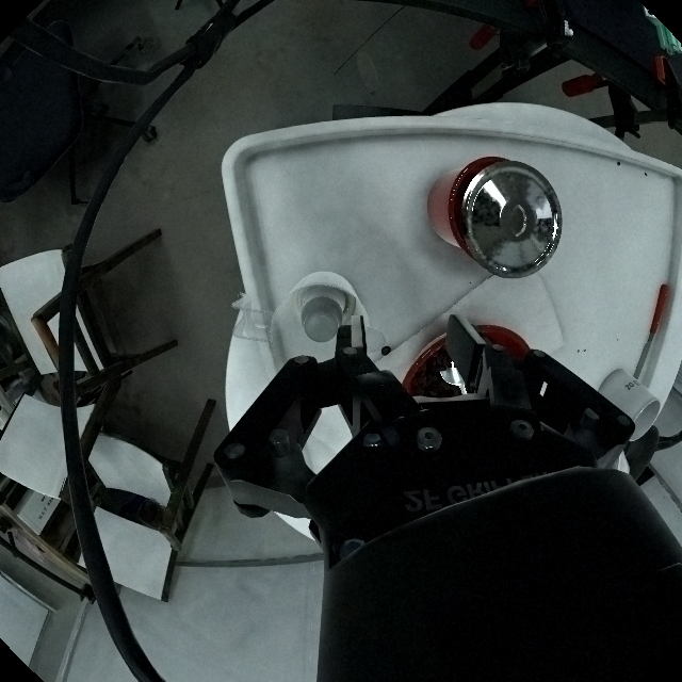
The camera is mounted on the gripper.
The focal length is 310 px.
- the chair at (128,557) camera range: 87.0 centimeters
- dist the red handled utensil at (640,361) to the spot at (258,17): 142.1 centimeters
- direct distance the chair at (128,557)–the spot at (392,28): 224.6 centimeters
